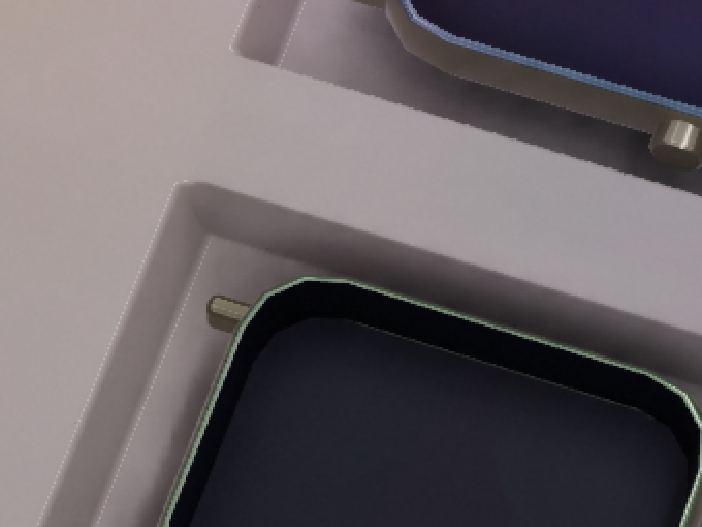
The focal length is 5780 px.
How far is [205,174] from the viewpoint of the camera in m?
0.549

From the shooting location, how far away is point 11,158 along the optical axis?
1.804 ft

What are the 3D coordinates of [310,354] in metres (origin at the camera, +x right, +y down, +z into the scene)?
(-0.004, 0.009, 0.544)

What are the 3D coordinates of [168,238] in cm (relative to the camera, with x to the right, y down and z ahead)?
(-1.7, -0.2, 54.8)

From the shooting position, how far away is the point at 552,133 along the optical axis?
560 mm

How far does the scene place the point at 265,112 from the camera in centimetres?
55.2

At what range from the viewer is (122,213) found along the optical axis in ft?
1.795

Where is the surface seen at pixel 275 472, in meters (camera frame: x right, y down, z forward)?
(-0.007, 0.019, 0.539)

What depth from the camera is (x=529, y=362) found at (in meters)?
0.541

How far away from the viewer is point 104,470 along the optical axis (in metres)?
0.544

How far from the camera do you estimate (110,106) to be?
0.552 metres

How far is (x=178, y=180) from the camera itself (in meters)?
0.549

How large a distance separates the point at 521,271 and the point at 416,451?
0.020m
